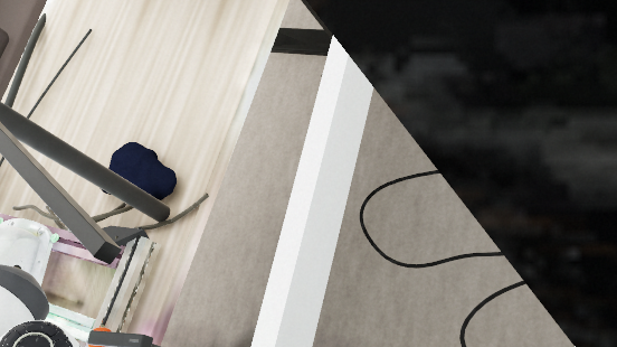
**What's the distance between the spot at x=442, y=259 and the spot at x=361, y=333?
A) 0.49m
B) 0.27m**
B) 0.27m

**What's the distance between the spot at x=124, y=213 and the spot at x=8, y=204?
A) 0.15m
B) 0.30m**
B) 0.30m

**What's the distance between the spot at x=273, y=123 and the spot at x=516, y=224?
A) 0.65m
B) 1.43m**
B) 1.43m

